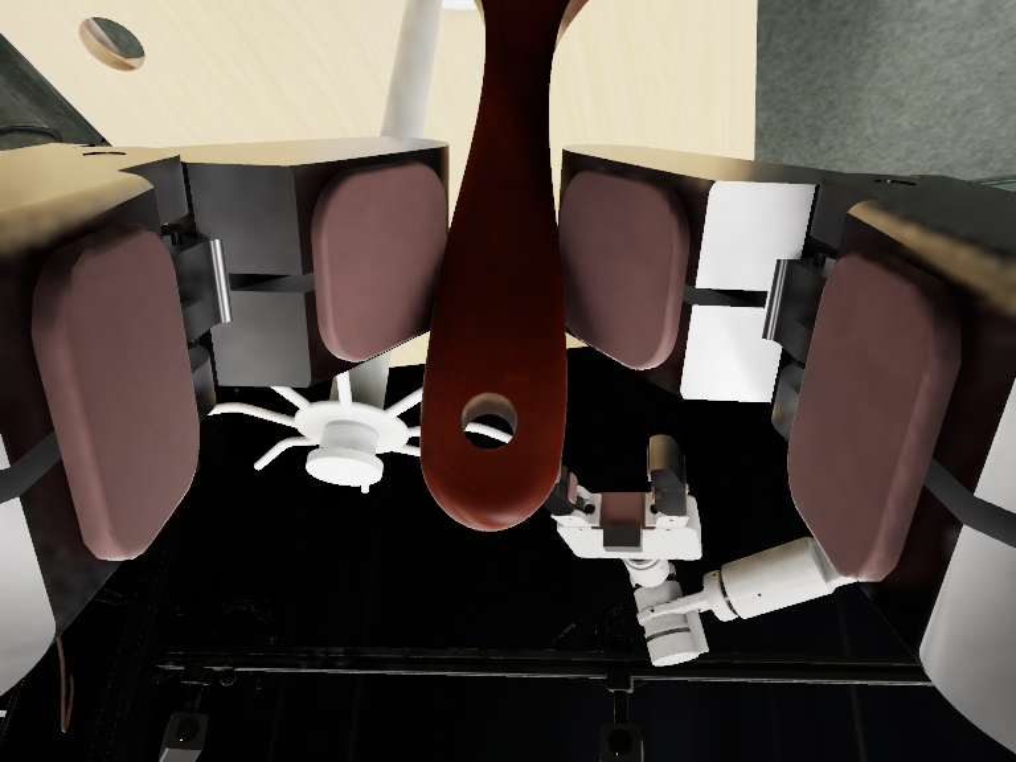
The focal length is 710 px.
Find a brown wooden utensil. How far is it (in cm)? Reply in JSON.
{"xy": [523, 371], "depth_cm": 11.6}
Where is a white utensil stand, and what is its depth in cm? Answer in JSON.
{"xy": [356, 409], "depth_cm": 23.0}
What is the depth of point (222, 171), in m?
0.096
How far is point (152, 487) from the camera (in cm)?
7.0
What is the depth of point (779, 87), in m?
1.317
